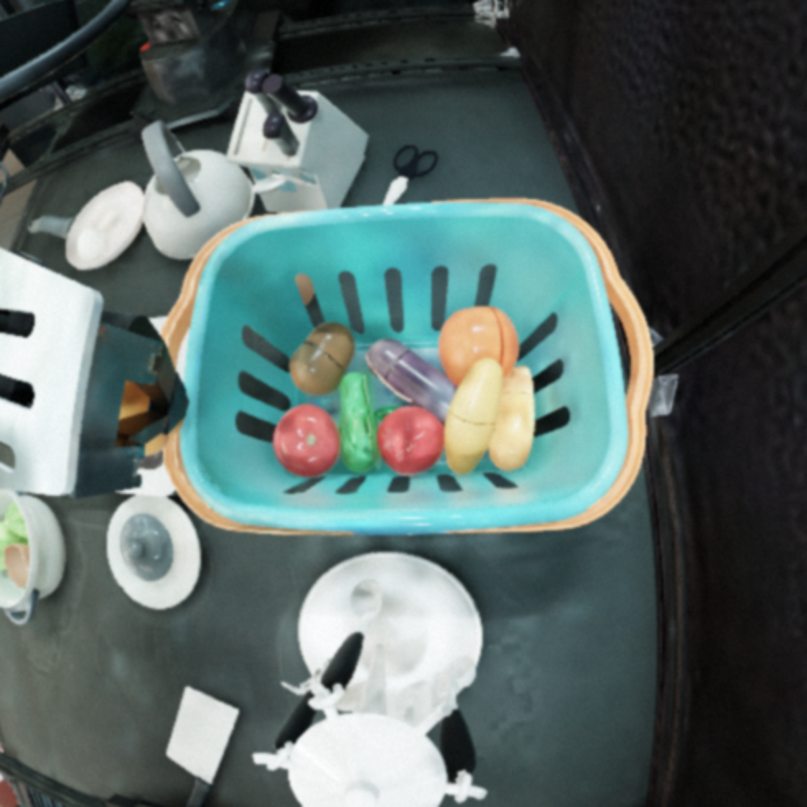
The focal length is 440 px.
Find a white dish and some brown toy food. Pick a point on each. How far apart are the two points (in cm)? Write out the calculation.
White dish: pixel (158, 598), depth ≈ 30.2 cm
Brown toy food: pixel (335, 348), depth ≈ 31.3 cm
Gap across the image ≈ 25.7 cm
Depth gap = 31.3 - 30.2 = 1.1 cm
Total distance = √(gap across the image² + depth gap²) = √(25.7² + 1.1²) = 25.7 cm
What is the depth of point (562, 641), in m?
0.285
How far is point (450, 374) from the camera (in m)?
0.308
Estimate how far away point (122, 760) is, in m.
0.261
